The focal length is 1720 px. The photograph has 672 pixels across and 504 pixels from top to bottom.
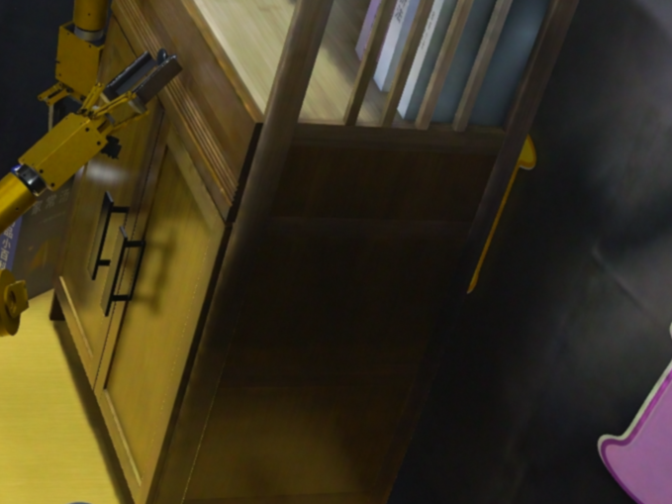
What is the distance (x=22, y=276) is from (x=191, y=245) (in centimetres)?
64.8

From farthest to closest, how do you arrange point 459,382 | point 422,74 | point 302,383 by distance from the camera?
1. point 459,382
2. point 302,383
3. point 422,74

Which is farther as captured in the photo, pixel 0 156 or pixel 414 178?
pixel 0 156

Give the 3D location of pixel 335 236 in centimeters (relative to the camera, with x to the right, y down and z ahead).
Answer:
(-0.1, -2.0, 212.5)

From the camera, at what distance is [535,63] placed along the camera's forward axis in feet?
6.814

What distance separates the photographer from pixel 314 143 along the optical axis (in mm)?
2028

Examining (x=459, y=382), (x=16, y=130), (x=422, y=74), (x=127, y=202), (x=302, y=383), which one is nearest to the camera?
(x=422, y=74)

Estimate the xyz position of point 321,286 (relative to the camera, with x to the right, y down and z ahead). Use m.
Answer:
(-0.019, 0.044, 2.167)

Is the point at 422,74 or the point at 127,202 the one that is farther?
the point at 127,202

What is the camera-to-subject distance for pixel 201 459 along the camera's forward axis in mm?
2273

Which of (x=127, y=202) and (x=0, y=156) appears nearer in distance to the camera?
(x=127, y=202)

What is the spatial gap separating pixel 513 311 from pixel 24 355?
2.525 feet

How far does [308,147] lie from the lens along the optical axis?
2029 millimetres

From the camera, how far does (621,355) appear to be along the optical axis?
2.249 meters

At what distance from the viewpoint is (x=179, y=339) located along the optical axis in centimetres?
220.5

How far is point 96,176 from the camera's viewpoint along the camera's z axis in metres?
2.535

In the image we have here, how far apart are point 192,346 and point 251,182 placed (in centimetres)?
25.0

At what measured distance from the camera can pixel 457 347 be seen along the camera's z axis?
2593 millimetres

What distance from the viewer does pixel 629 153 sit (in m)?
2.234

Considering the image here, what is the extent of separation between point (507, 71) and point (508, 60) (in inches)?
0.60

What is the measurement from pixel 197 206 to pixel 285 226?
0.137 metres

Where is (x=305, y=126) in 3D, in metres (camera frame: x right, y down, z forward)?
(-0.036, -0.147, 2.009)

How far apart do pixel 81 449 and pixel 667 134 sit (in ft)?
3.176
